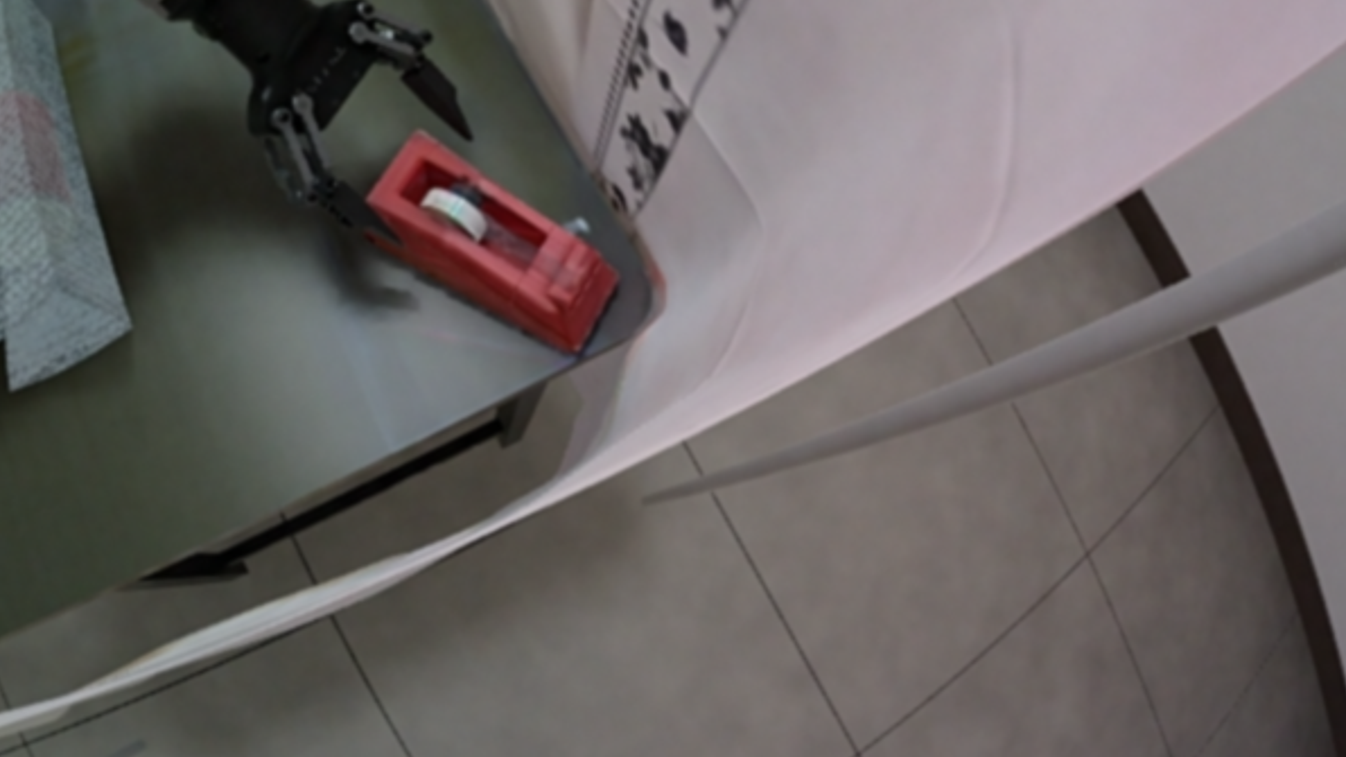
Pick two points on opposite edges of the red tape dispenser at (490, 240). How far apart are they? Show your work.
True size ≈ 16.2 cm
Edges: (381, 178), (603, 305)
Size in the image = sqrt((603 - 381)^2 + (305 - 178)^2) = 256 px
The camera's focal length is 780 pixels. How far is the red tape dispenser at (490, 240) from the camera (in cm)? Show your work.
Depth = focal length * true size / size in the image = 780 * 16.2 / 256 = 49.4 cm
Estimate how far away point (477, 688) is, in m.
1.08
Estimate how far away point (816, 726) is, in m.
1.13
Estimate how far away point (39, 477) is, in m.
0.42
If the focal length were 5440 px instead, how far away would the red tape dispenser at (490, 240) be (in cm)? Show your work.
Depth = focal length * true size / size in the image = 5440 * 16.2 / 256 = 344.2 cm
